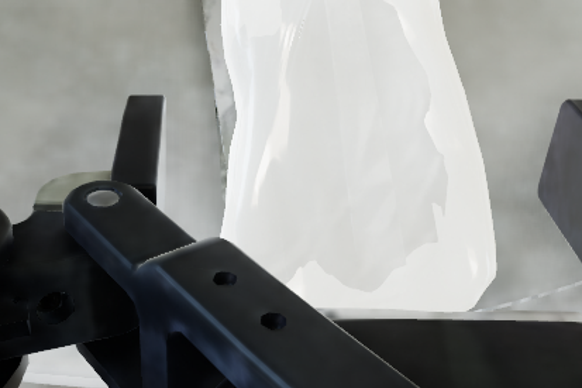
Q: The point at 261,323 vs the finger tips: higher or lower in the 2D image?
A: lower
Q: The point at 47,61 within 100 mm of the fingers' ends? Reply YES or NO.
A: YES
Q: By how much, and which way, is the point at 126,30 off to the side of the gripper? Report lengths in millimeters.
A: left by 48
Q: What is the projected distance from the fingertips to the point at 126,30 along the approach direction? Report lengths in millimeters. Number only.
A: 34
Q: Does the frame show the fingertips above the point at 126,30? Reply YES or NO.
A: NO
